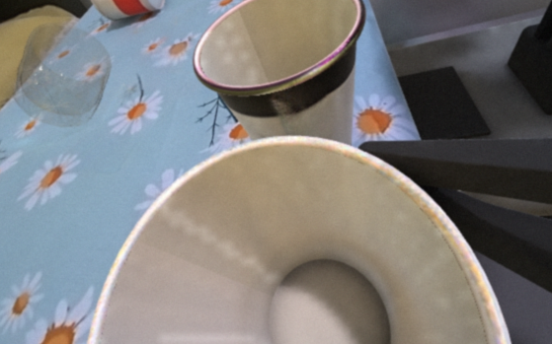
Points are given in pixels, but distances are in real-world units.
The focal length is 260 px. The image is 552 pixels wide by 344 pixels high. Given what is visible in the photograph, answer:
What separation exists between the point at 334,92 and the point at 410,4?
101.2cm

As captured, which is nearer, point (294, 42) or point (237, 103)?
point (237, 103)

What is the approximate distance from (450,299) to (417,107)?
0.584 metres

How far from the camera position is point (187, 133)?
0.768 ft

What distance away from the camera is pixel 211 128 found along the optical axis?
22.8cm

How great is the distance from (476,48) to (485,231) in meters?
0.736

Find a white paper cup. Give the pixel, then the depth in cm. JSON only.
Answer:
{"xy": [282, 32], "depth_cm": 14.5}

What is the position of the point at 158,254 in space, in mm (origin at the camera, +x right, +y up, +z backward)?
(-33, -23, -74)

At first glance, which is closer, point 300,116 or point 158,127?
point 300,116

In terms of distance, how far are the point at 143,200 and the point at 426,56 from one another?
0.696 meters

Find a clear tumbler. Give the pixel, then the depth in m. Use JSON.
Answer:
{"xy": [72, 78], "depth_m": 0.259}

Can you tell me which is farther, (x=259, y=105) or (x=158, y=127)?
(x=158, y=127)

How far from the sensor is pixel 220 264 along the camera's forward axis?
0.096 m

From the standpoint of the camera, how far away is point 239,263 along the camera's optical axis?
105 mm

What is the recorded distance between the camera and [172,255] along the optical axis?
0.078 metres

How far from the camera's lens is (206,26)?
1.124 ft

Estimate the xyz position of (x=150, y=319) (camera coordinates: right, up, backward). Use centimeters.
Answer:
(-3.3, -3.8, -7.0)

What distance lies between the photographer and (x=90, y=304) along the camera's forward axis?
0.555 feet

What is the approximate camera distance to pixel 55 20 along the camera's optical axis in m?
0.785
